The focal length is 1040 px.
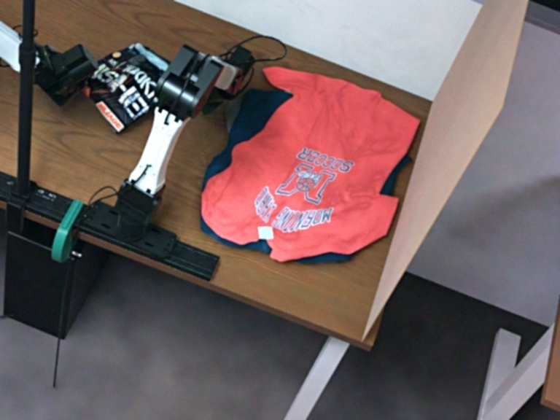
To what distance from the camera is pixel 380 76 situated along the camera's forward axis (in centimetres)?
279.3

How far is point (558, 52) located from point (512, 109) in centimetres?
22.8

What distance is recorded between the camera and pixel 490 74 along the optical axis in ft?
6.453

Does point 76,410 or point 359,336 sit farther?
point 76,410

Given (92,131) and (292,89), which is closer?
(92,131)

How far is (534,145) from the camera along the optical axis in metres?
2.819

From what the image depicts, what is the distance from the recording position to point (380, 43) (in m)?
2.710

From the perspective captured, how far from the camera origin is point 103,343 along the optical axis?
2.976 m

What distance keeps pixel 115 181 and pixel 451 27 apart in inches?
36.26

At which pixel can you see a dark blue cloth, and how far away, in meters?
(250,111), 2.603 meters

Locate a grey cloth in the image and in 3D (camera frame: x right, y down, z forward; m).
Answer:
(232,111), at (-0.120, -0.247, 2.606)

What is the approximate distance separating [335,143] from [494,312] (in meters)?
1.074

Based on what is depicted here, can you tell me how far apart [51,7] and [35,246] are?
2.024 ft

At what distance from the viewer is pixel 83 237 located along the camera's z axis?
2.313 m

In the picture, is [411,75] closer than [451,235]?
Yes

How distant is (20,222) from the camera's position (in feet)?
7.570

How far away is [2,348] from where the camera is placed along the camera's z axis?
289.6 centimetres

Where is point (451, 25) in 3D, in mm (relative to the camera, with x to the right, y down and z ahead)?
(429, -462, 2602)

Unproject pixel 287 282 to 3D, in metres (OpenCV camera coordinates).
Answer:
(0.017, 0.164, 2.349)

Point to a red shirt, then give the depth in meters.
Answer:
(323,192), 2.484 meters
